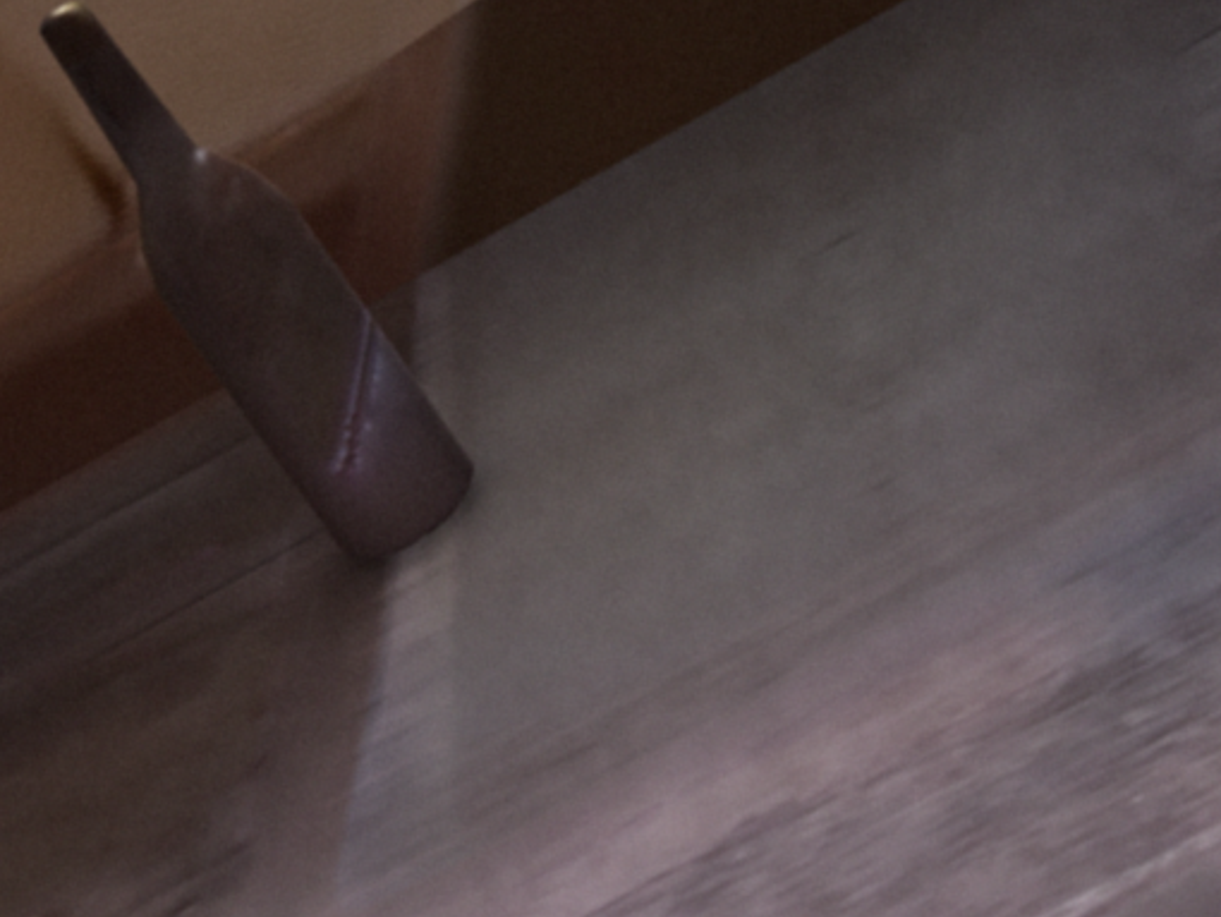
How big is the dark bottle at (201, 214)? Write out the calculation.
Real span ≈ 25.8 cm
Opposite edges: (56, 7), (426, 536)
Apparent span = √((426 - 56)² + (536 - 7)²) = 646 px
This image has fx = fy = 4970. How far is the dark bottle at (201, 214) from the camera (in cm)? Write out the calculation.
Depth = focal length × real span / apparent span = 4970 × 25.8 / 646 = 198.5 cm
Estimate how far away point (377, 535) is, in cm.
197.0
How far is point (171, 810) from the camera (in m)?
1.899
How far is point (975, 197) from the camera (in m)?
1.956
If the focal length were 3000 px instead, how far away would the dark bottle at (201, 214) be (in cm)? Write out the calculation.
Depth = focal length × real span / apparent span = 3000 × 25.8 / 646 = 119.8 cm
